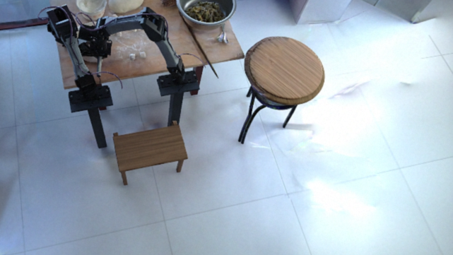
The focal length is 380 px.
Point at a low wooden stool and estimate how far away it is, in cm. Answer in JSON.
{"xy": [148, 147], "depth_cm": 212.9}
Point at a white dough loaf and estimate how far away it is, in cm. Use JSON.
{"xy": [134, 2], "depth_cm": 219.5}
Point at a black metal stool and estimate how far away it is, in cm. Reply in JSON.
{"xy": [242, 133], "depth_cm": 243.8}
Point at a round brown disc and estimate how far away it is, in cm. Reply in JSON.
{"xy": [246, 62], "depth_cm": 207.5}
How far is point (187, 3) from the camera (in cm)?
226.8
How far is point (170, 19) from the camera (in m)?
2.23
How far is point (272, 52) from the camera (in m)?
2.10
